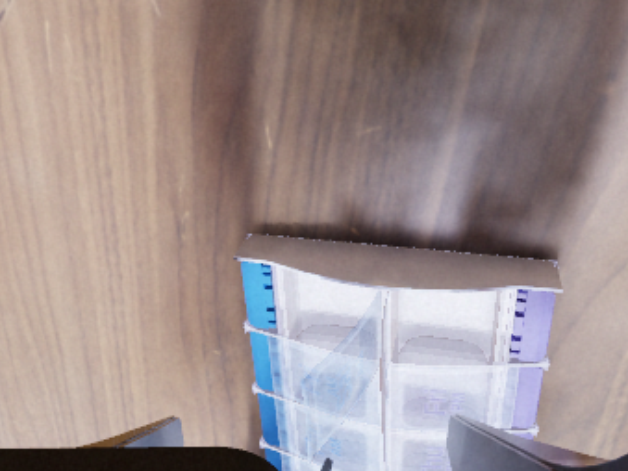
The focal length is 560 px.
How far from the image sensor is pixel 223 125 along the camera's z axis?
7.80 inches

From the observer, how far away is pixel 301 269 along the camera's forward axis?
0.196m

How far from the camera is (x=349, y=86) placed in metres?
0.178

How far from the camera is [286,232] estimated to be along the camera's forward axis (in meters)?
0.215

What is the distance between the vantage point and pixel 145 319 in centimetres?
26.0

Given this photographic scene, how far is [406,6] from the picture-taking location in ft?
0.527

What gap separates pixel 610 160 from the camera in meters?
0.169

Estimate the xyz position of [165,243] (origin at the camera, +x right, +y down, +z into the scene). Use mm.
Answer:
(-59, 1, 234)

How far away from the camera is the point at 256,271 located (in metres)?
0.207

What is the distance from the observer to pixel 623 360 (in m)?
0.206
